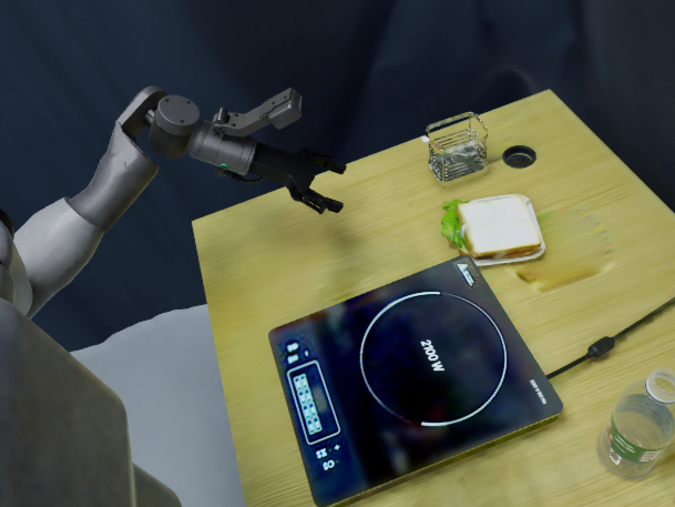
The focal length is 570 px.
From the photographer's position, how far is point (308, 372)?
85.6 cm

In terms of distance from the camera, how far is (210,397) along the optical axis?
1765 mm

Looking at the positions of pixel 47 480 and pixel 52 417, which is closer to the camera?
pixel 47 480

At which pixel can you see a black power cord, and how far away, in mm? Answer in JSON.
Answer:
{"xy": [609, 344], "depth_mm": 819}

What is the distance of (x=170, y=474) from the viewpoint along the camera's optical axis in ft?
5.40

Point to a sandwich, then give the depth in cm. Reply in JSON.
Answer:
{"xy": [472, 230], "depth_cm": 95.9}

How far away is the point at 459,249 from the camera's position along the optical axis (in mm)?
981

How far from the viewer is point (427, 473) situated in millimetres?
776

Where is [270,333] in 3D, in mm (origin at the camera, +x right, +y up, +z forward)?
(-105, -126, 908)

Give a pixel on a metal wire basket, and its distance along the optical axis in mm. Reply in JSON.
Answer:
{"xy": [443, 172], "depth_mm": 1052}

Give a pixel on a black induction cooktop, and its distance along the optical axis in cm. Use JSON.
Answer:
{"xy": [399, 411], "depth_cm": 79.4}

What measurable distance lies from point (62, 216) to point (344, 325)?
43.0 cm

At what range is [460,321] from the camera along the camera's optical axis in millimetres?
857

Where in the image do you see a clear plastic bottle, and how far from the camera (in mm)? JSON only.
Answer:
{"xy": [638, 437], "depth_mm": 635}

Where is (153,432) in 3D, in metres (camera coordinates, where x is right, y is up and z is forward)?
(-0.554, -0.536, 1.733)

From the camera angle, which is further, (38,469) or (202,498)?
(202,498)

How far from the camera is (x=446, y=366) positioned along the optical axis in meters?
0.82

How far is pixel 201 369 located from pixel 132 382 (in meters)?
0.23

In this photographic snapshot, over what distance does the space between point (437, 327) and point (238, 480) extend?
0.99 m

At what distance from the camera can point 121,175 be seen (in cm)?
75.1

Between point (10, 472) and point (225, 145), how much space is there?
1.792ft

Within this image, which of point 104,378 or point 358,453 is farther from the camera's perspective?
point 104,378
